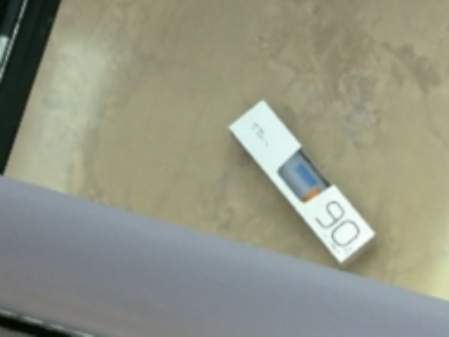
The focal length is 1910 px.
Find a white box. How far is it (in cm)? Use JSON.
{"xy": [341, 220], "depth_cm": 192.2}
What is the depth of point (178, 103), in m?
2.012
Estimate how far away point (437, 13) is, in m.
2.026
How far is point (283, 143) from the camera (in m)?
1.949
